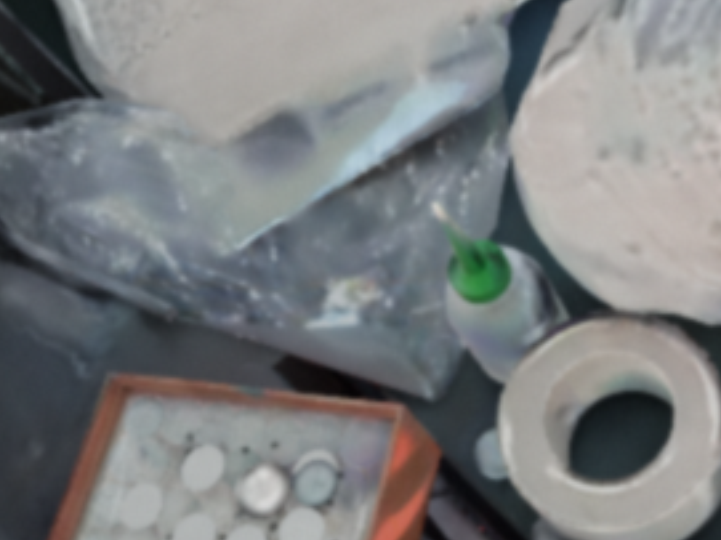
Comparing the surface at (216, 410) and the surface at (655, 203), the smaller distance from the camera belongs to the surface at (655, 203).
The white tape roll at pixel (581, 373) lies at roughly 72cm from the camera.
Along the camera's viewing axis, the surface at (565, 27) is 72cm out.
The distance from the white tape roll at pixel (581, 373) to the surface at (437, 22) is 28cm.
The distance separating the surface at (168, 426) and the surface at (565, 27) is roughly 32cm.
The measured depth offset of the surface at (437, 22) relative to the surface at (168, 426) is 12cm.
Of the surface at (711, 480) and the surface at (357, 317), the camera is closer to the surface at (711, 480).
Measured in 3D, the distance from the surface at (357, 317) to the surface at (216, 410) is 12cm.
